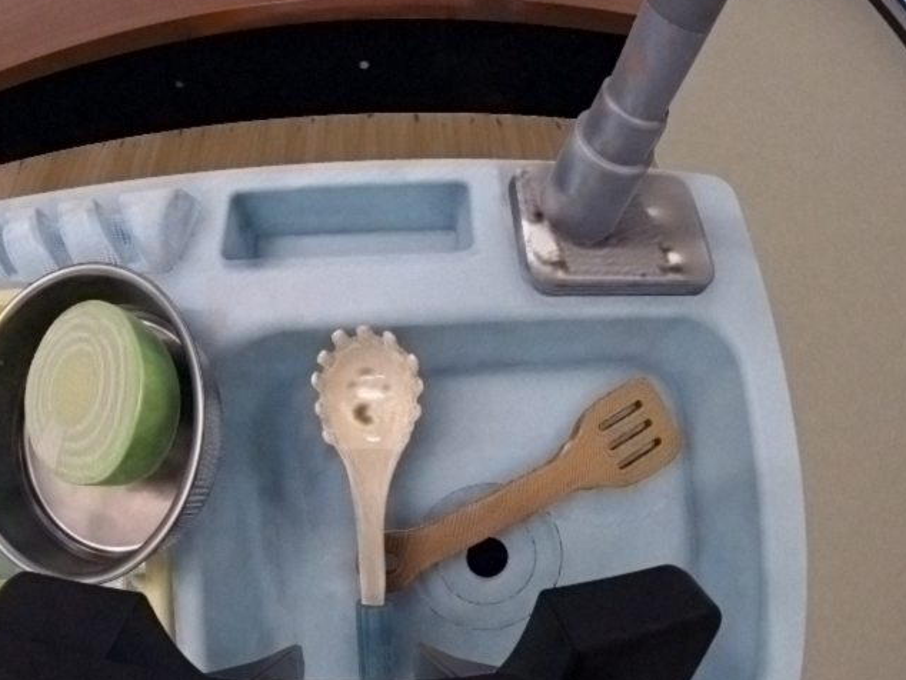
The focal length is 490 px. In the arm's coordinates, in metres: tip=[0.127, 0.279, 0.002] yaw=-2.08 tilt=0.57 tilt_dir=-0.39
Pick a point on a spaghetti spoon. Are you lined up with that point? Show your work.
Spaghetti spoon: at (373, 399)
Spot straight below the gripper: (364, 630)
Error right in the picture ≈ 0.007 m
Error up in the picture ≈ 0.088 m
Picture right, in the arm's axes = (cos(yaw), sin(yaw)) = (cos(-2.08), sin(-2.08)) = (-0.487, -0.873)
Picture up, in the arm's axes = (-sin(yaw), cos(yaw)) = (0.873, -0.487)
Move = error right × picture right + error up × picture up = 0.007 × (-0.487, -0.873) + 0.088 × (0.873, -0.487) = (0.073, -0.049) m
New position = tip + move = (0.127, 0.279) + (0.073, -0.049) = (0.200, 0.230) m
Length of the move = √(0.073² + (-0.049)²) = 0.088 m
Lined up (within 0.02 m)? 0.088 ≥ 0.02, so no
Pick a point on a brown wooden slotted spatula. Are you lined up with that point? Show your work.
Brown wooden slotted spatula: at (580, 456)
Spot straight below the gripper: (364, 630)
Error right in the picture ≈ 0.095 m
Error up in the picture ≈ 0.064 m
Picture right, in the arm's axes = (cos(yaw), sin(yaw)) = (cos(-2.08), sin(-2.08)) = (-0.487, -0.873)
Picture up, in the arm's axes = (-sin(yaw), cos(yaw)) = (0.873, -0.487)
Move = error right × picture right + error up × picture up = 0.095 × (-0.487, -0.873) + 0.064 × (0.873, -0.487) = (0.010, -0.114) m
New position = tip + move = (0.127, 0.279) + (0.010, -0.114) = (0.137, 0.165) m
Length of the move = √(0.010² + (-0.114)²) = 0.114 m
Lined up (within 0.02 m)? 0.114 ≥ 0.02, so no
